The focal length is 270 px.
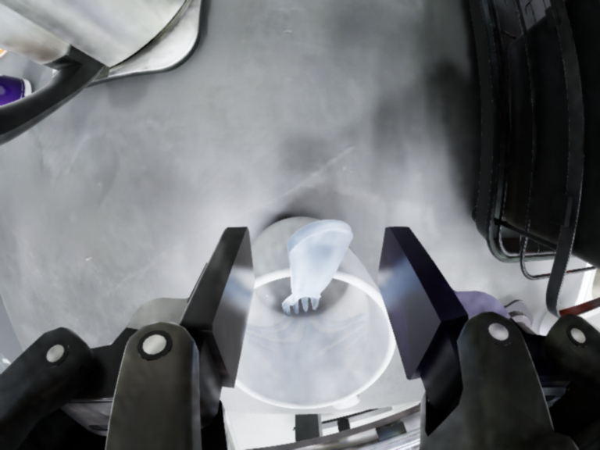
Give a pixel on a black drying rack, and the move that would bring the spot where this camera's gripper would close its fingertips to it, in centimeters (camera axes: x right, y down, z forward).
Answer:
[559,251], offset (12.7, 0.5, 1.3)

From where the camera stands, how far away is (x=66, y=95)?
11.8 cm

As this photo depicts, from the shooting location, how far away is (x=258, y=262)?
0.125m

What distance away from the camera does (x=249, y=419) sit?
1.362m

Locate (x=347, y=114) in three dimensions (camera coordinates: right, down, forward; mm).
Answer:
(36, -84, 193)

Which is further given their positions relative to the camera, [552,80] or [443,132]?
[443,132]

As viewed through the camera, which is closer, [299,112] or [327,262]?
[327,262]

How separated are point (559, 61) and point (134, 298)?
1.228 ft

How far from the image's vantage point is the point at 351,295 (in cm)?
19.4

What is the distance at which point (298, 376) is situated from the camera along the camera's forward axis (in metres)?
0.148

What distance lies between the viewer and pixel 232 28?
17.4 cm

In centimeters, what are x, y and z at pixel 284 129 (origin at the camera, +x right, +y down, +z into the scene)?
(-1.1, -7.1, 19.4)

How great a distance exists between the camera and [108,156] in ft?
0.637

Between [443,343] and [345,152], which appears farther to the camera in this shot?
[345,152]

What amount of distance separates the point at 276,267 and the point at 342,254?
0.127 feet

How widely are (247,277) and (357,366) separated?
0.104 metres

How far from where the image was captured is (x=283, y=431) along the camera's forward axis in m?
1.393

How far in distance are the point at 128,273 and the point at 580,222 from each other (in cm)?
32.9

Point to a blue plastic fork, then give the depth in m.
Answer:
(334, 237), 0.071 m
